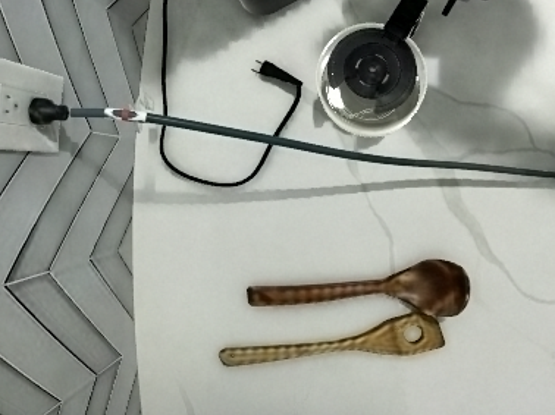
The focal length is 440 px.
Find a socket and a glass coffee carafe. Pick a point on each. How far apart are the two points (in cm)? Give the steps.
Socket: at (8, 79), depth ≈ 30.3 cm
Glass coffee carafe: at (372, 62), depth ≈ 43.9 cm
Gap across the image ≈ 32.4 cm
Depth gap = 43.9 - 30.3 = 13.6 cm
Total distance = √(gap across the image² + depth gap²) = √(32.4² + 13.6²) = 35.1 cm
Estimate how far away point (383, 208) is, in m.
0.548
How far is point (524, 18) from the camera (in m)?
0.514
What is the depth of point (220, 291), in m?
0.572
